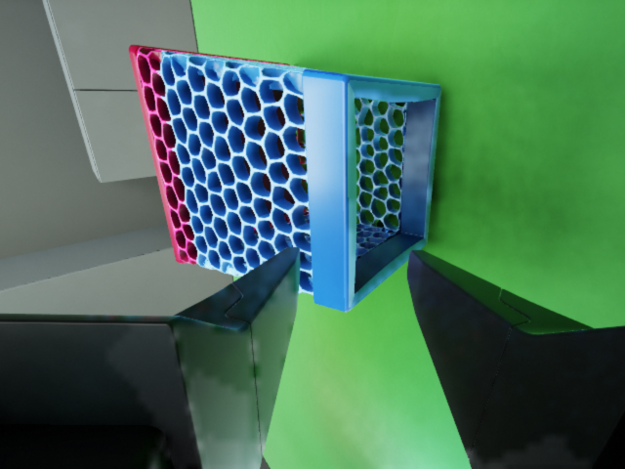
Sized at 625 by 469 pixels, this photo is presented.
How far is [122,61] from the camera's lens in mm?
1478

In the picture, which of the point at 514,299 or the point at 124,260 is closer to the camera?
the point at 514,299

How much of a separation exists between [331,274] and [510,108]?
0.375ft

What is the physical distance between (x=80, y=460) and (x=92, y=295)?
198.0 cm

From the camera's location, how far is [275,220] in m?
0.154

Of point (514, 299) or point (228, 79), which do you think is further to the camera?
point (228, 79)

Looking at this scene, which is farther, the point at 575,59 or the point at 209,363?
the point at 575,59

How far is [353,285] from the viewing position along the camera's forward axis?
0.451 feet

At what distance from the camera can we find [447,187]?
0.182 metres

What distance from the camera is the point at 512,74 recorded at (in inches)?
5.54

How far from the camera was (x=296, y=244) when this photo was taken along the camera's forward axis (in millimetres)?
148

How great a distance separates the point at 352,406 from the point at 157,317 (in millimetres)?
356

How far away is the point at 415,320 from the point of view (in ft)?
0.754

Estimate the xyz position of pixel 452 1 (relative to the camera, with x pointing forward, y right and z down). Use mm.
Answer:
(155, 70, -116)

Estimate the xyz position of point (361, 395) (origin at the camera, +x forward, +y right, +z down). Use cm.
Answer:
(31.7, 5.0, 16.1)

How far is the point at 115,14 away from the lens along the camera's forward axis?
1.420m

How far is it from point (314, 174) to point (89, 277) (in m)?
1.888
